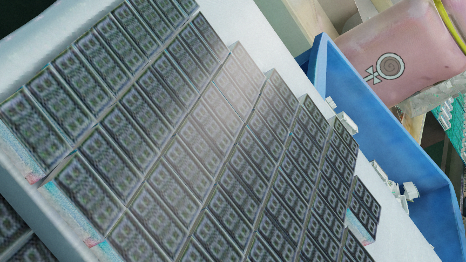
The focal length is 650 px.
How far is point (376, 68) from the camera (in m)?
0.62
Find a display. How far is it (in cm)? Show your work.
Location: (148, 40)
Edge pixels: (117, 6), (156, 53)
Apparent span = √((156 - 117)² + (53 - 6)²) = 61 px
True span ≈ 2.3 cm
Distance = focal length × true span / apparent span = 650 × 2.3 / 61 = 24.5 cm
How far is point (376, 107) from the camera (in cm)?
51.3
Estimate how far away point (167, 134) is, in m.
0.23
